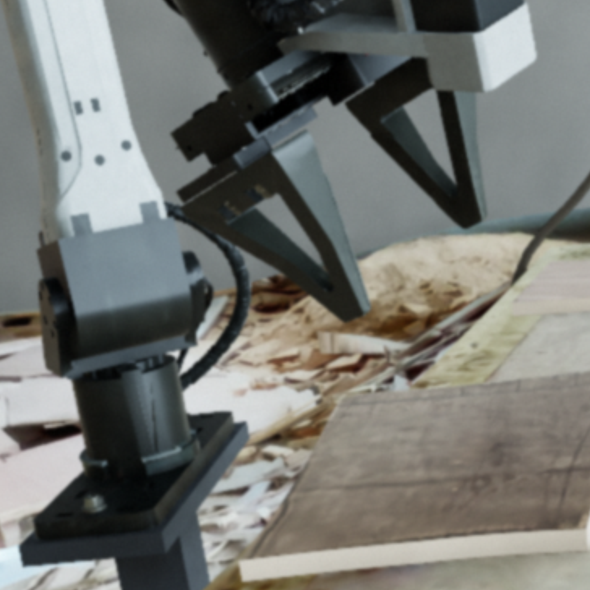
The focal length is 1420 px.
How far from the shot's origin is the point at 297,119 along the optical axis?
1.932 feet

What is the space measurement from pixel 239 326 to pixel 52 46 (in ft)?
0.719

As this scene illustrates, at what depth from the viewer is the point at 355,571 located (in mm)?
509

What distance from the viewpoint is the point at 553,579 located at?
0.475 m

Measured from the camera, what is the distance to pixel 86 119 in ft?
2.561

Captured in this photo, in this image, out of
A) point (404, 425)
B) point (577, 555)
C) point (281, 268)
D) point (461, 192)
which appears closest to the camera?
point (577, 555)

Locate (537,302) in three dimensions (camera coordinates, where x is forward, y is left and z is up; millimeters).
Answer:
(886, -152, -5)

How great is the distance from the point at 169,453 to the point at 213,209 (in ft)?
0.943

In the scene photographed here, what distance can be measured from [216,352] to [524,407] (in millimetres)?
304

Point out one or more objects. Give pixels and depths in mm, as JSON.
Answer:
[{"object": "black power cord", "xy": [530, 248], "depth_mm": 1087}, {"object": "brown board", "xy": [381, 504], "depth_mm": 549}]

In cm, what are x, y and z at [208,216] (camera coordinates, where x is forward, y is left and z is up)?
(56.3, 3.4, 3.1)

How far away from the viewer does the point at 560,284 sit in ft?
3.040

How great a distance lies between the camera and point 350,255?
1.798 ft

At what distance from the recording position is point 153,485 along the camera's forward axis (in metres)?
0.794

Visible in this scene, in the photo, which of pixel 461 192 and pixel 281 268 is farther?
pixel 461 192

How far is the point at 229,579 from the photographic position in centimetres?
52.9

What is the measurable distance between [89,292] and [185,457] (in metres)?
0.118

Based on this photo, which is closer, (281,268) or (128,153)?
(281,268)
